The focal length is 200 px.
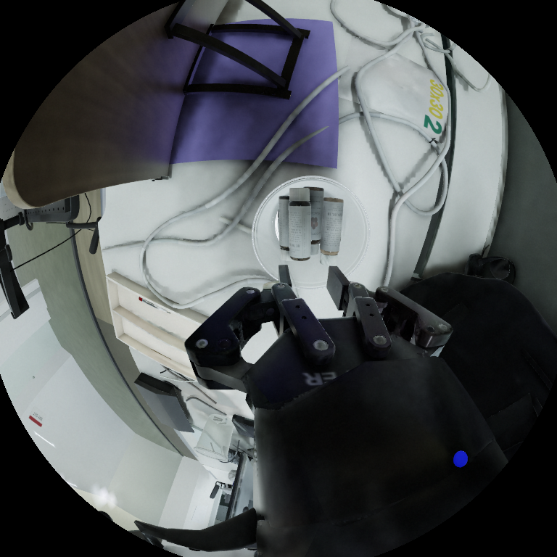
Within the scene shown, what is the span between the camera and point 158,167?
7.59 inches

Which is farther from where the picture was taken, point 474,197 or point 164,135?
point 474,197

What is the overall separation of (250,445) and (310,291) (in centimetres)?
78.7

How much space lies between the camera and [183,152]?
227 mm

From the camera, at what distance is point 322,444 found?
2.9cm

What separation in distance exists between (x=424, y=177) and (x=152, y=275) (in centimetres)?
45.2

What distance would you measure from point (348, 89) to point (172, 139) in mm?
249

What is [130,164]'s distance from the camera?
0.118 m

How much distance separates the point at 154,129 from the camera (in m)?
0.140

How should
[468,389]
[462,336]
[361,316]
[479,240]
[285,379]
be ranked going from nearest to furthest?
1. [285,379]
2. [361,316]
3. [468,389]
4. [462,336]
5. [479,240]

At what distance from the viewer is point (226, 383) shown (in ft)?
0.249

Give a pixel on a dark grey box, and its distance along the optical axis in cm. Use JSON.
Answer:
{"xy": [160, 405], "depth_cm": 47.1}

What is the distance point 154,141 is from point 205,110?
10.1 cm

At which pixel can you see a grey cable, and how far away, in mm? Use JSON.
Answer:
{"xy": [403, 121], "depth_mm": 172}

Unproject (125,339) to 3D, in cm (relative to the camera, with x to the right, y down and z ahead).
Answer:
(-39.0, 15.4, 39.7)

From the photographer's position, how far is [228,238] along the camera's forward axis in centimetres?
28.1

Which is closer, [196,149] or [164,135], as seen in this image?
[164,135]

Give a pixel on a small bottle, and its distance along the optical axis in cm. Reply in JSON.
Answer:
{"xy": [299, 217], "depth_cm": 19.4}

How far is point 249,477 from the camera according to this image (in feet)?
1.633

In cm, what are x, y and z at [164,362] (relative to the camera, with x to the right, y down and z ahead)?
(-27.2, 20.0, 40.2)
